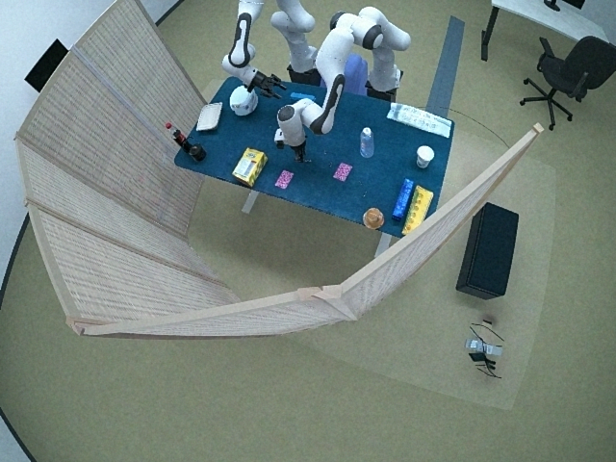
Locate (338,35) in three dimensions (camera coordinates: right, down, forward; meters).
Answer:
(0.107, -0.689, 0.902)

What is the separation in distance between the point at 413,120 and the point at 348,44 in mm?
612

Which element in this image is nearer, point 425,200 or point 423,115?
point 425,200

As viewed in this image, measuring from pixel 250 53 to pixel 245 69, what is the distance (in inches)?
3.96

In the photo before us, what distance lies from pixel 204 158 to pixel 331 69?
2.856ft

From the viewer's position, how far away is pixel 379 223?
1.256 m

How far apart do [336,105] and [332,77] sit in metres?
0.115

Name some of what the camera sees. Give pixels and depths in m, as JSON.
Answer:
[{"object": "yellow food packet", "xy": [243, 168], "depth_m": 1.390}, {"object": "clear water bottle", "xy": [369, 140], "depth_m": 1.238}, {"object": "white plastic packet", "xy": [431, 124], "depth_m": 1.366}, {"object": "blue box", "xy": [405, 186], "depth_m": 1.244}]

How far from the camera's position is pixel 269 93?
4.399ft

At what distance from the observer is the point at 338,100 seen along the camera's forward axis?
1.061 meters

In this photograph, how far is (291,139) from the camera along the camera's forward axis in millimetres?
1181

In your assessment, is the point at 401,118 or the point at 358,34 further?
the point at 401,118

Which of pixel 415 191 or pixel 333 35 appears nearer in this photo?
pixel 333 35

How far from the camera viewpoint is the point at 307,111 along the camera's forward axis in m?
1.102

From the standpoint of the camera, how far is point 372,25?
915mm

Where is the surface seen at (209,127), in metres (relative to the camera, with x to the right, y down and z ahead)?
(-0.549, -0.576, 1.547)

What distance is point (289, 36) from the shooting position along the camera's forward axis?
1396 millimetres

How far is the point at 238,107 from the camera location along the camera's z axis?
1.510 metres
